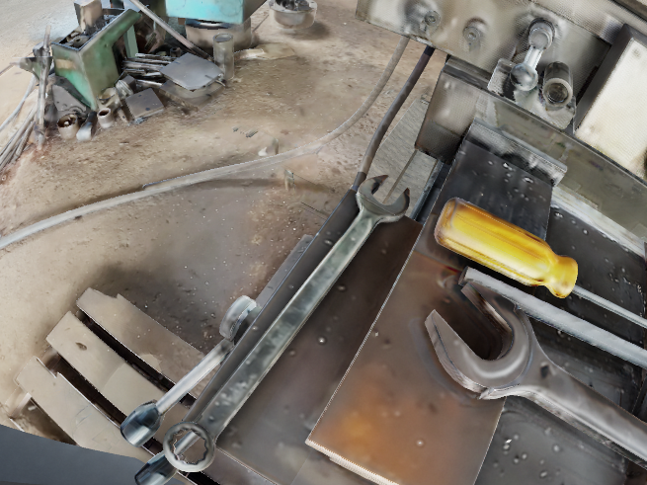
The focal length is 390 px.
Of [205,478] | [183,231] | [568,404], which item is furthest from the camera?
[183,231]

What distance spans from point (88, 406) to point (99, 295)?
0.325m

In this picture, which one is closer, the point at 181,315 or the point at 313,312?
the point at 313,312

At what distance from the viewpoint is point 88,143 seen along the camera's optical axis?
4.686 ft

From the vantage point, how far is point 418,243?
0.254m

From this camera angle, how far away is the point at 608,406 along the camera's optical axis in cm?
18.1

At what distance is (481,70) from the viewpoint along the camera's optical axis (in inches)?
12.06

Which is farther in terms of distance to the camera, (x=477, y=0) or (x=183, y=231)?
(x=183, y=231)

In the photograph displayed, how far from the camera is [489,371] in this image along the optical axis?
0.194 metres

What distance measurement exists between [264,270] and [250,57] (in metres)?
1.267

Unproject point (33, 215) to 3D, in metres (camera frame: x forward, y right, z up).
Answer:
(1.199, -1.093, 0.089)

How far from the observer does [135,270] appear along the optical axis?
113.8 cm

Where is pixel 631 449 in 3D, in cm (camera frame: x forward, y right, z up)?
(16.6, 18.8, -13.1)

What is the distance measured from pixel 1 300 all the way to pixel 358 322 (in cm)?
132.7

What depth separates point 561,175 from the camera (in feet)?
0.957

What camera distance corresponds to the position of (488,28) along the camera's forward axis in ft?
0.860

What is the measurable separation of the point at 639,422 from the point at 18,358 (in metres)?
1.363
